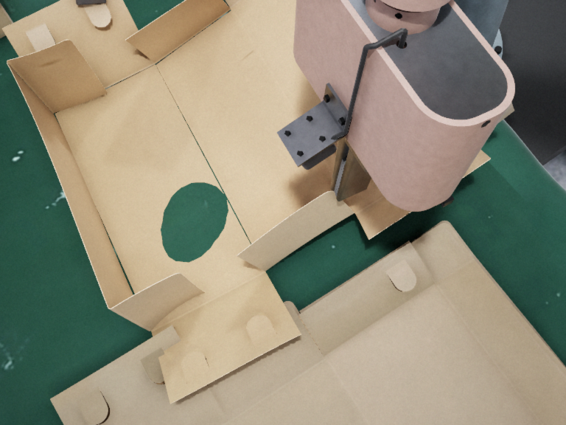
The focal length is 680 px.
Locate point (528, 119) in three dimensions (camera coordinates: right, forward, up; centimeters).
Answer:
(32.0, 88.6, 12.0)

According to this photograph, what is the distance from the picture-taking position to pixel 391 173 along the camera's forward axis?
377mm

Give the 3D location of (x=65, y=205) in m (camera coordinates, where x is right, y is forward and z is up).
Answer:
(-0.196, 0.613, 0.006)

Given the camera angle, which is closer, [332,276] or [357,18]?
[357,18]

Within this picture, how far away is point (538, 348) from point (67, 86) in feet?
1.509

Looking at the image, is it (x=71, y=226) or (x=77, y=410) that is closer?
(x=77, y=410)

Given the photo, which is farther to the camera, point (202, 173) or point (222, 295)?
point (202, 173)

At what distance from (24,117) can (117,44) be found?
11.4 cm

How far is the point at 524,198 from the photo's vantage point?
583 millimetres

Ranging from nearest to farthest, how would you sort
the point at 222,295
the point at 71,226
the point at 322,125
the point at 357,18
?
the point at 357,18, the point at 322,125, the point at 222,295, the point at 71,226

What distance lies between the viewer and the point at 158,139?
0.630m

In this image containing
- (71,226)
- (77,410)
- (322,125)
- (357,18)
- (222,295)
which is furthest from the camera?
(71,226)

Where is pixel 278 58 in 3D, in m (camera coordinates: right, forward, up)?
(-0.004, 0.616, 0.139)

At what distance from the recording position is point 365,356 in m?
0.539

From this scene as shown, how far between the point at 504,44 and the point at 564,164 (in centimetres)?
18.4

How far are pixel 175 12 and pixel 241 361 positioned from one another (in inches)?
12.30

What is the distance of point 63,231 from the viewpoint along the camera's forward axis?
604mm

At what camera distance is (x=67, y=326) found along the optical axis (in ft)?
1.875

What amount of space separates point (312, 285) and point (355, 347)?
2.47 inches

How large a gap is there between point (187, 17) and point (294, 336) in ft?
1.013

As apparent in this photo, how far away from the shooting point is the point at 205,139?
2.045 feet

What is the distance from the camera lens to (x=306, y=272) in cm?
57.3

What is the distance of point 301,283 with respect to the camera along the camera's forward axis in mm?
570
